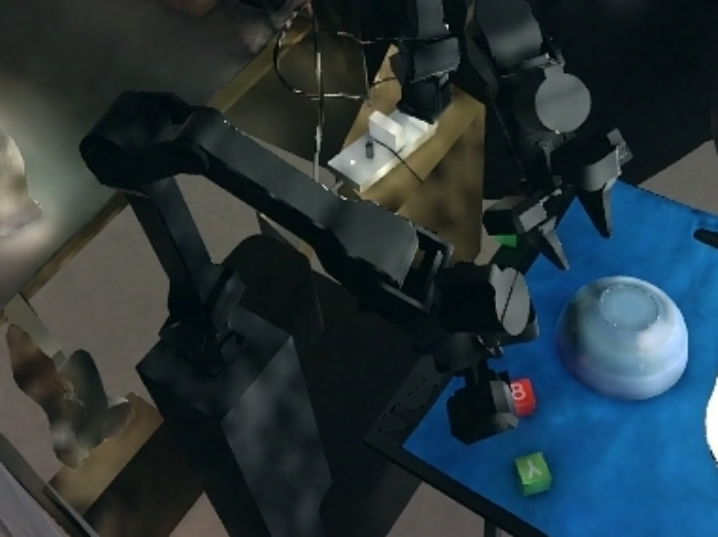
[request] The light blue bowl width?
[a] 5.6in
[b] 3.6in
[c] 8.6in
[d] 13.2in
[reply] a
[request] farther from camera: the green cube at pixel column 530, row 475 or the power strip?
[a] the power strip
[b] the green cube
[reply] a
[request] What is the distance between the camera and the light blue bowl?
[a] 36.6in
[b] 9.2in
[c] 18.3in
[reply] a
